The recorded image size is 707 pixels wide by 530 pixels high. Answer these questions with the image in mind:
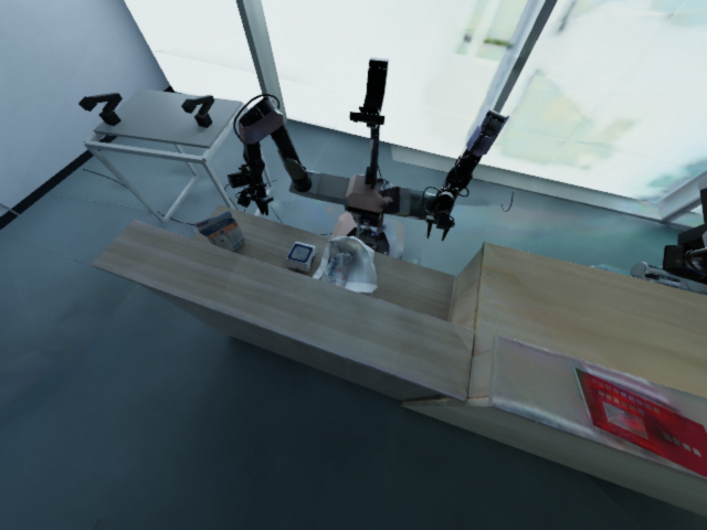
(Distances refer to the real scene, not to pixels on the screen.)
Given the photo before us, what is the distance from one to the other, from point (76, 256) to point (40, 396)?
3.262 ft

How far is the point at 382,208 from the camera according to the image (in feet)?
4.16

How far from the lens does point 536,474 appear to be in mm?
1397

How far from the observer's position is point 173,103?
5.467 ft

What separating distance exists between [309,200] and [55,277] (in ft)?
6.41

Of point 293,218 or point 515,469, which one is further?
point 293,218

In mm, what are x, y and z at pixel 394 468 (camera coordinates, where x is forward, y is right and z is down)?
(1394, 224, 1101)

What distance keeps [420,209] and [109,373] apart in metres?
2.08

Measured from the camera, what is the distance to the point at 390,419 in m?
1.51

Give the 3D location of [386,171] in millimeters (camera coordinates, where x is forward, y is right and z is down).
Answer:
(2504, 316, -905)

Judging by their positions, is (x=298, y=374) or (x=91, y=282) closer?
(x=298, y=374)

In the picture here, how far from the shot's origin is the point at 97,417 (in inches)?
58.05

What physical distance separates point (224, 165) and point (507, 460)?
10.232 ft

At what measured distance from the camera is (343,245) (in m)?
1.14

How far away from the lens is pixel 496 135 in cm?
80.4

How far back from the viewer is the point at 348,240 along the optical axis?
110.5 cm

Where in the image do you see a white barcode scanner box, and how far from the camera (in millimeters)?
(302,261), 1073 millimeters
